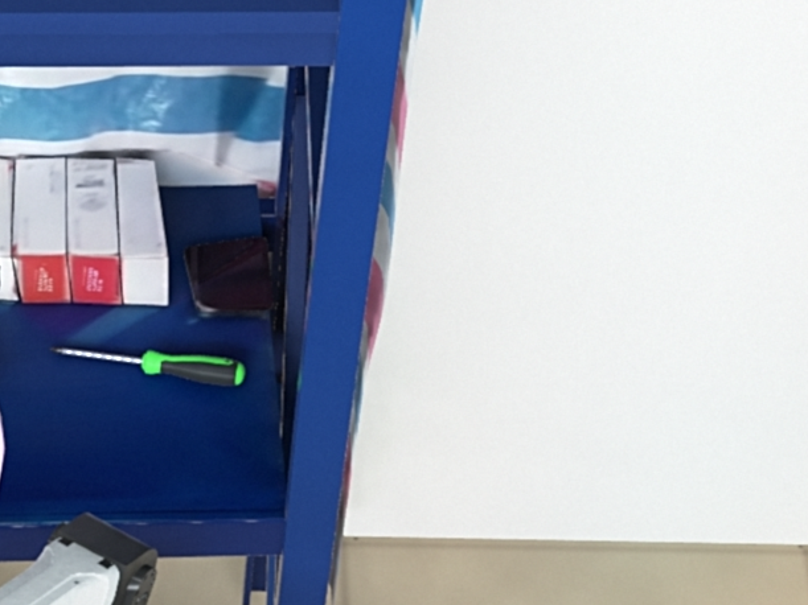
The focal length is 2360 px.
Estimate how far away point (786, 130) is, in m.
2.456
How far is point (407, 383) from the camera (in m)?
2.775
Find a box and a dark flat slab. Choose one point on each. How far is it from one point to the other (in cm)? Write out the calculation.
Box: pixel (39, 181), depth ≈ 229.1 cm
Dark flat slab: pixel (242, 272), depth ≈ 231.5 cm
Difference in the image plane ≈ 21.5 cm
Depth difference = 231.5 - 229.1 = 2.4 cm
Distance = √(difference in the image plane² + depth difference²) = √(21.5² + 2.4²) = 21.6 cm
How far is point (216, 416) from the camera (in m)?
2.215
